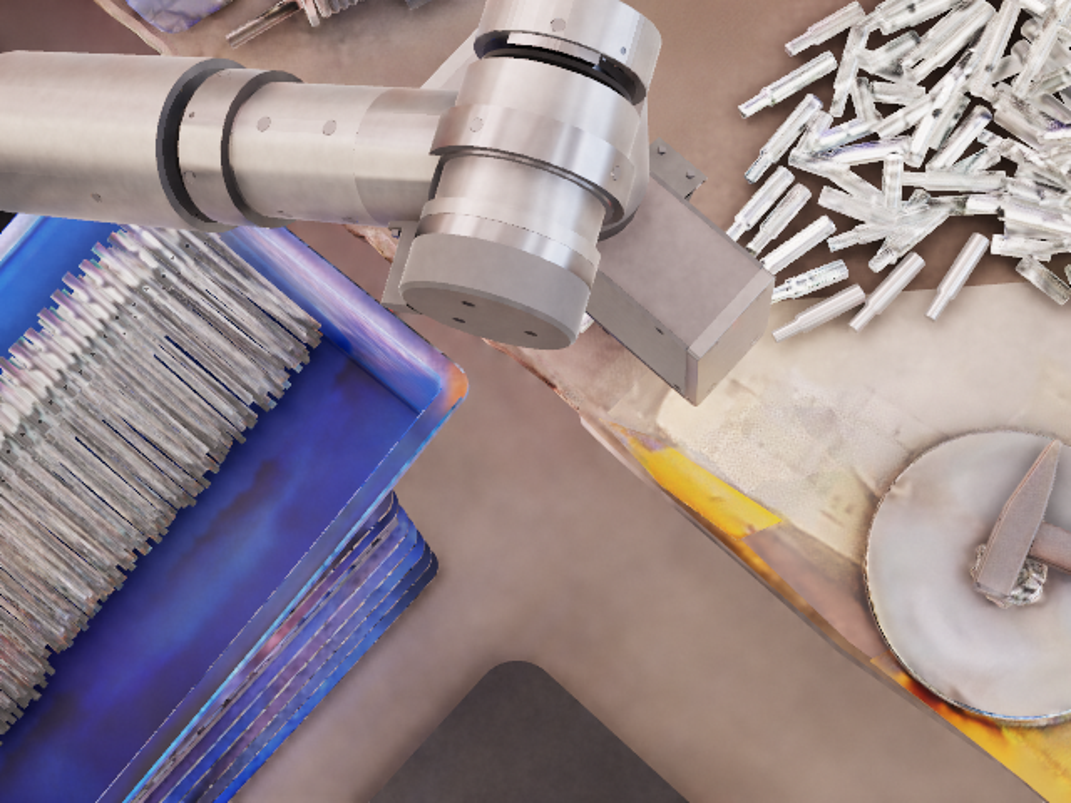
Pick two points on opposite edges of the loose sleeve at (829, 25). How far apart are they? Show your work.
True span ≈ 4.0 cm
Edge pixels: (786, 51), (861, 8)
Span in pixels = √((861 − 786)² + (51 − 8)²) = 86 px
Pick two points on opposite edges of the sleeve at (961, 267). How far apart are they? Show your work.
True span ≈ 4.6 cm
Edge pixels: (928, 319), (983, 235)
Span in pixels = √((983 − 928)² + (319 − 235)²) = 100 px
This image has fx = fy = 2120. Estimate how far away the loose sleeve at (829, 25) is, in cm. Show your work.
Distance = focal length × true span ÷ span in pixels = 2120 × 4.0 ÷ 86 = 98.6 cm
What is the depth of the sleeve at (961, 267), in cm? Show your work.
Distance = focal length × true span ÷ span in pixels = 2120 × 4.6 ÷ 100 = 97.5 cm
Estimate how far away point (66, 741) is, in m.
1.205
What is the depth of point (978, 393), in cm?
95.1
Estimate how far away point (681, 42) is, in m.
0.997
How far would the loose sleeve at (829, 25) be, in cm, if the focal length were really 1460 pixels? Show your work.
Distance = focal length × true span ÷ span in pixels = 1460 × 4.0 ÷ 86 = 67.9 cm
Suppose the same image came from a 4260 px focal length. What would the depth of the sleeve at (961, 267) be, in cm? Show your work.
Distance = focal length × true span ÷ span in pixels = 4260 × 4.6 ÷ 100 = 196.0 cm
